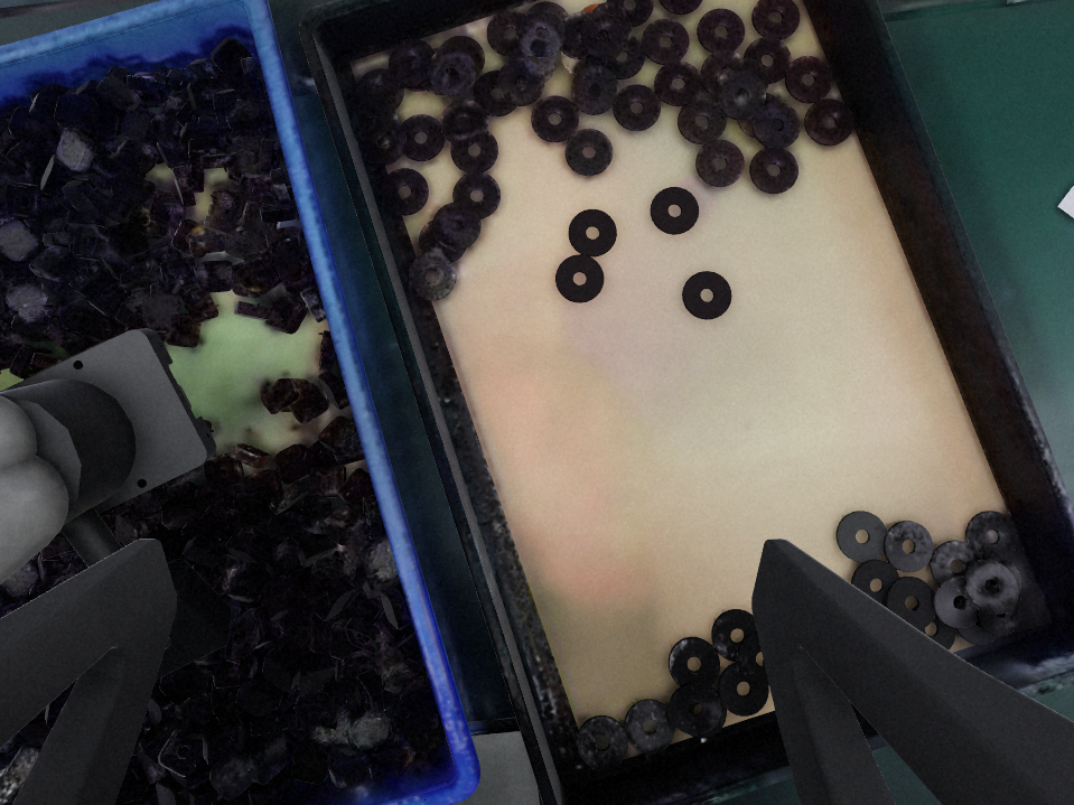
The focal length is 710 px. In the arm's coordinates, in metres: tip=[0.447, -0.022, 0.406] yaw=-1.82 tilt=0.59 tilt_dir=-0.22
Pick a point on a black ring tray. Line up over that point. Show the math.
Black ring tray: pixel (843, 307)
Where the gripper would land: (501, 456)
Offset right in the picture ≈ 0.206 m
Offset up in the picture ≈ 0.087 m
Picture right, in the arm's axes = (cos(yaw), sin(yaw)) = (cos(-1.82), sin(-1.82)) = (-0.247, -0.969)
Picture up, in the arm's axes = (-sin(yaw), cos(yaw)) = (0.969, -0.247)
Move = offset right × picture right + offset up × picture up = 0.206 × (-0.247, -0.969) + 0.087 × (0.969, -0.247) = (0.033, -0.221) m
New position = tip + move = (0.447, -0.022) + (0.033, -0.221) = (0.480, -0.243) m
Length of the move = √(0.033² + (-0.221)²) = 0.223 m
Lined up before moving (within 0.02 m)? 0.223 ≥ 0.02, so no
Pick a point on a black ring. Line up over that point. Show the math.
Black ring: pixel (694, 303)
Where the gripper would land: (501, 456)
Offset right in the picture ≈ 0.117 m
Offset up in the picture ≈ 0.090 m
Picture right, in the arm's axes = (cos(yaw), sin(yaw)) = (cos(-1.82), sin(-1.82)) = (-0.247, -0.969)
Picture up, in the arm's axes = (-sin(yaw), cos(yaw)) = (0.969, -0.247)
Move = offset right × picture right + offset up × picture up = 0.117 × (-0.247, -0.969) + 0.090 × (0.969, -0.247) = (0.058, -0.136) m
New position = tip + move = (0.447, -0.022) + (0.058, -0.136) = (0.505, -0.158) m
Length of the move = √(0.058² + (-0.136)²) = 0.148 m
Lined up before moving (within 0.02 m)? 0.148 ≥ 0.02, so no
